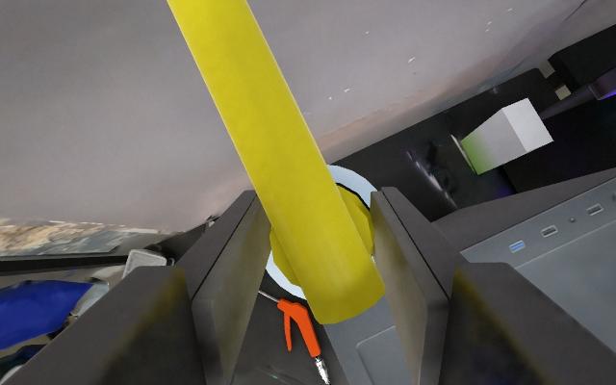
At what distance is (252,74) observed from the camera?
0.048 metres

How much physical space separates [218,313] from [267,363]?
767 mm

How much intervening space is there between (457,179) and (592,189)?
47.4 cm

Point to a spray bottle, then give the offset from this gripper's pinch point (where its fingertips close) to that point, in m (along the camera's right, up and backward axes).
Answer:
(326, 226), offset (-0.001, 0.003, 0.043)

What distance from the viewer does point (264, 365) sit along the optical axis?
27.51 inches

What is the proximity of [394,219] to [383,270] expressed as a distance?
1.3 cm

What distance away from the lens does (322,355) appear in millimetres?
692

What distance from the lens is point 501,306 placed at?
0.030 meters

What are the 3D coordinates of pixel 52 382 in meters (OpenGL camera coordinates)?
(-0.021, -0.015, -0.024)

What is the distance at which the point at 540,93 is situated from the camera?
756mm

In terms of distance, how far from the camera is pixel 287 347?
701mm

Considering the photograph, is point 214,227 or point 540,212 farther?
point 540,212

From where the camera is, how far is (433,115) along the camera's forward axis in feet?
2.523

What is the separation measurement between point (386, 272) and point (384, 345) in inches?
9.47

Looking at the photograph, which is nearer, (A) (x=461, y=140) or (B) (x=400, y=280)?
(B) (x=400, y=280)

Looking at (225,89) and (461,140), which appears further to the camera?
(461,140)

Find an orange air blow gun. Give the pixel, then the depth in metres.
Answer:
(311, 338), 0.682 metres

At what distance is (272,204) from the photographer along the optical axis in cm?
4.8

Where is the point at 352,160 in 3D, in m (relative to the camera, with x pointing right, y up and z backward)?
(0.117, 0.084, -0.766)
